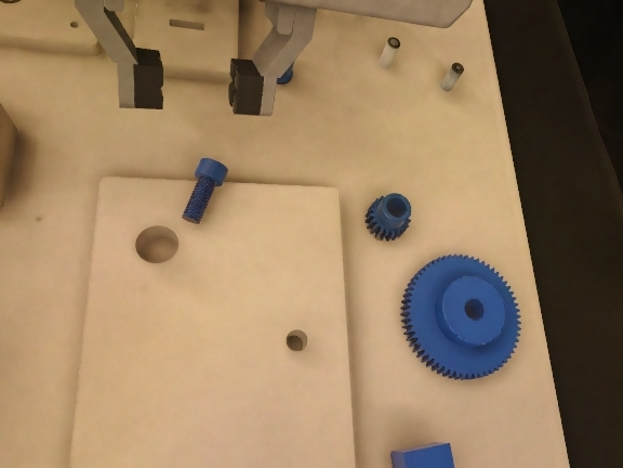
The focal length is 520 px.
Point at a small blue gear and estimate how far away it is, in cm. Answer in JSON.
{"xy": [395, 206], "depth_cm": 26.6}
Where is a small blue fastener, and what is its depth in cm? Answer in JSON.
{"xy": [212, 176], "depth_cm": 22.7}
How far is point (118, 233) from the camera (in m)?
0.219
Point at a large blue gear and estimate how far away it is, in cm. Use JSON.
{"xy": [458, 289], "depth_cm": 24.9}
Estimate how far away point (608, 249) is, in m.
0.314
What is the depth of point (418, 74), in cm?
31.5
